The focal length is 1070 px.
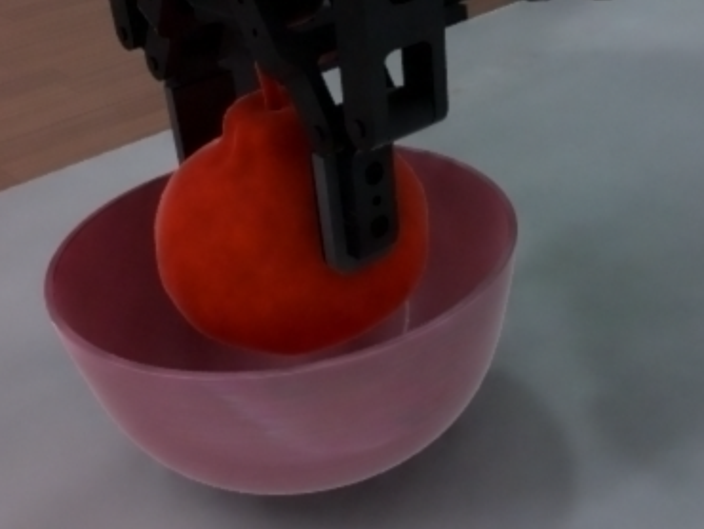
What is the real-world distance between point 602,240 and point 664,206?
4.2 cm

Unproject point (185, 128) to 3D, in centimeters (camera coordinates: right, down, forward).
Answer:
(-5.4, -4.4, 34.5)

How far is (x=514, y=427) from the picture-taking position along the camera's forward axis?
0.360 meters

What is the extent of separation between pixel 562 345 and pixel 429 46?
0.173 metres

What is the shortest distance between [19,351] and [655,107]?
0.355 metres

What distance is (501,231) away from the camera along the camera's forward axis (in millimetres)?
342

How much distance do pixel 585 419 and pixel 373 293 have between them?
0.096 meters

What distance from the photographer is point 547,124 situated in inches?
22.73

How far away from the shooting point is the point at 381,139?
259 millimetres

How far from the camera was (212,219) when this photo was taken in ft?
1.003

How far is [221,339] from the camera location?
0.323 metres

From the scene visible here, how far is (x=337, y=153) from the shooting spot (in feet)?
0.926

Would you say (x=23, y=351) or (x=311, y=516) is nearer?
(x=311, y=516)

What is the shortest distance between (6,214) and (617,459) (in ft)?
1.155

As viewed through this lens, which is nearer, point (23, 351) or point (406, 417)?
point (406, 417)

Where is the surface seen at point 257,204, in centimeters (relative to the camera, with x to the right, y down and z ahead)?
(-2.7, -1.7, 30.2)

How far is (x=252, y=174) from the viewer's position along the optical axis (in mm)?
308

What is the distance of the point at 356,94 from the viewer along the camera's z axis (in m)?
0.256

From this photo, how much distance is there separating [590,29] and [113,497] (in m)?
0.485

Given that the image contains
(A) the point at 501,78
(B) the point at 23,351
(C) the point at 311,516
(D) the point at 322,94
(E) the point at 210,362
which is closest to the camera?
(D) the point at 322,94

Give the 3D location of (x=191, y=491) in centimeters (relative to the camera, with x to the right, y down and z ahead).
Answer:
(-5.2, 7.4, 35.1)

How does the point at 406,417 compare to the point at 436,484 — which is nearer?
the point at 406,417

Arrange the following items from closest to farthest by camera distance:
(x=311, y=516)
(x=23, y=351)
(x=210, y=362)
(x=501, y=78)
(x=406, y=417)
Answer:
(x=406, y=417), (x=311, y=516), (x=210, y=362), (x=23, y=351), (x=501, y=78)
